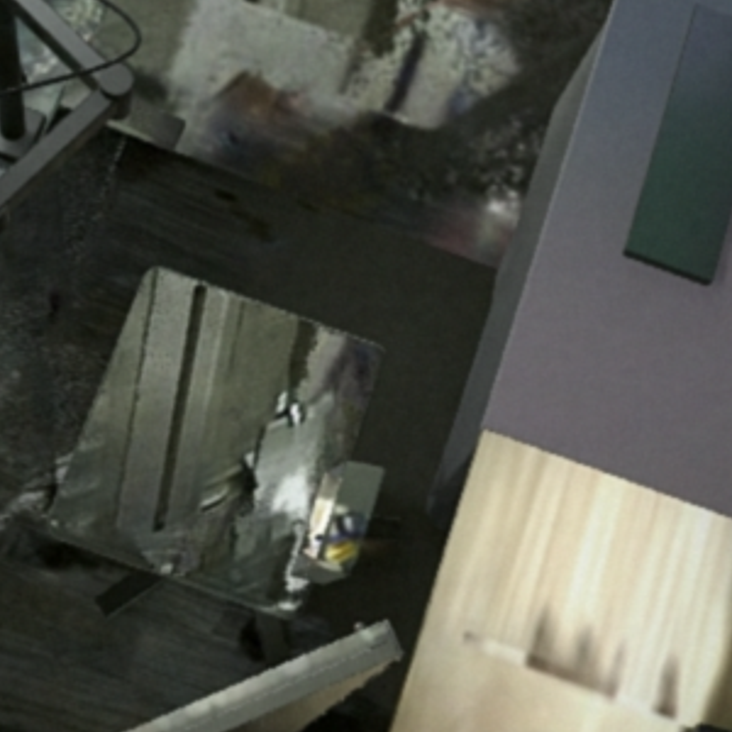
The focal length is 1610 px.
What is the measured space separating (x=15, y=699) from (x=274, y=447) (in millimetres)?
720

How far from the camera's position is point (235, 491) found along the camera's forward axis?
8.056 feet

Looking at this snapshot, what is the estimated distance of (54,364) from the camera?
2988 mm

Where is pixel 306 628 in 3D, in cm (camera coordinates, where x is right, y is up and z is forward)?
(-10.9, -47.4, 291.4)

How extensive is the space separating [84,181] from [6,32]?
1.442m

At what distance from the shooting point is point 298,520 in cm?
245.7

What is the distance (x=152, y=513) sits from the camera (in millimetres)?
2425

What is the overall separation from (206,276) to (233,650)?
71.3cm

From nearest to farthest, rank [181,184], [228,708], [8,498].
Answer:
1. [228,708]
2. [8,498]
3. [181,184]

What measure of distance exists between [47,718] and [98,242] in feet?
2.932

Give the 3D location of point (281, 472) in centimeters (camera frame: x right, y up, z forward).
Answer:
(-13.0, -16.3, 247.6)

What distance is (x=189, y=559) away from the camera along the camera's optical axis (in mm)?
2412

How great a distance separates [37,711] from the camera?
279.6 cm

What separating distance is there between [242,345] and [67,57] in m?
1.007

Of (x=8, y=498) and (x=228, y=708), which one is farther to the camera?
(x=8, y=498)

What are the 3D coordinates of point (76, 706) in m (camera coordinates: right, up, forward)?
(-0.505, -0.594, 2.809)

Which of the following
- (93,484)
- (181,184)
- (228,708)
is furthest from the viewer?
(181,184)

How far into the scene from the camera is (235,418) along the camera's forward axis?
8.171 feet

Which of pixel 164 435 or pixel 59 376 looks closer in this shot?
pixel 164 435

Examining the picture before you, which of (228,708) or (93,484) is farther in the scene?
(93,484)

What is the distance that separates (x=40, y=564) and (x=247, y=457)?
60.3 cm

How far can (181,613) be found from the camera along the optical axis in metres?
2.886

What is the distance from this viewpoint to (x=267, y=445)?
2.486 m
